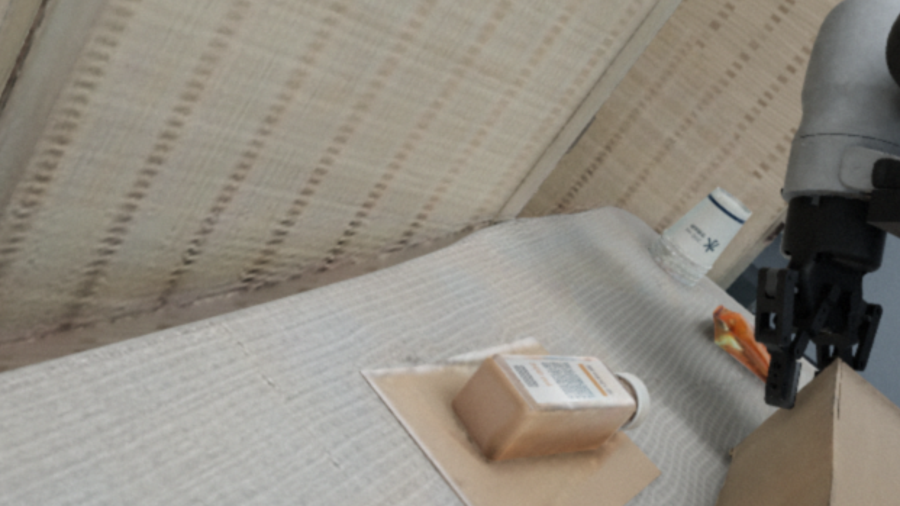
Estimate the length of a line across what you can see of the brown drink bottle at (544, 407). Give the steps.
Real size ≈ 6.2 cm
Edges: (544, 355), (544, 455)
Size in the image = 455 - 355 = 100 px
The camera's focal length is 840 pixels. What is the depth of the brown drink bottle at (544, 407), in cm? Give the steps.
Distance from the camera = focal length · real size / size in the image = 840 · 6.2 / 100 = 52.1 cm
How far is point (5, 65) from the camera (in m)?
0.471
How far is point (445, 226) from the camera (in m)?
0.796
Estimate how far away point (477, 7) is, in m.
0.631
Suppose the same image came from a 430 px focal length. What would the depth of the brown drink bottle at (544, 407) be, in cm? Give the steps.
Distance from the camera = focal length · real size / size in the image = 430 · 6.2 / 100 = 26.7 cm
